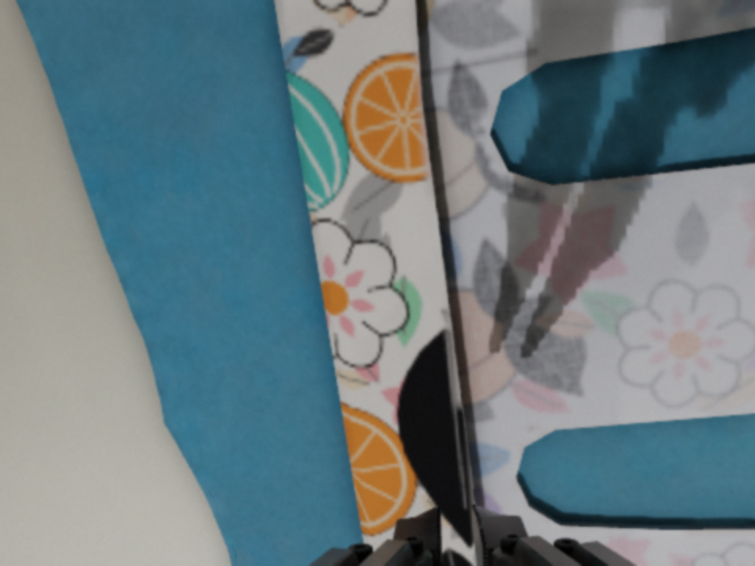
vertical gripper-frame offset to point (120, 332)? Around 2.4 in up, I think.
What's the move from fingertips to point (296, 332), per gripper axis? It's 2.5 in left, 2.5 in up and 1.2 in forward.
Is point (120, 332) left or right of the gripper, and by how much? Close to 5.8 in left.
